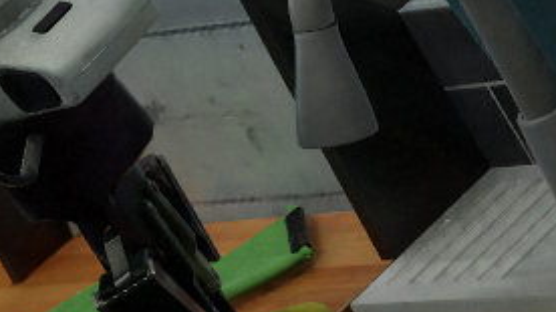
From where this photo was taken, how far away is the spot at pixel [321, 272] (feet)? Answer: 8.5 feet.
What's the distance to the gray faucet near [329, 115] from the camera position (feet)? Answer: It's about 7.6 feet away.
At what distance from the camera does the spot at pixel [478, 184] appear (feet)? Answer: It's about 8.4 feet away.
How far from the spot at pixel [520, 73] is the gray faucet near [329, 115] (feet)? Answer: approx 0.3 feet
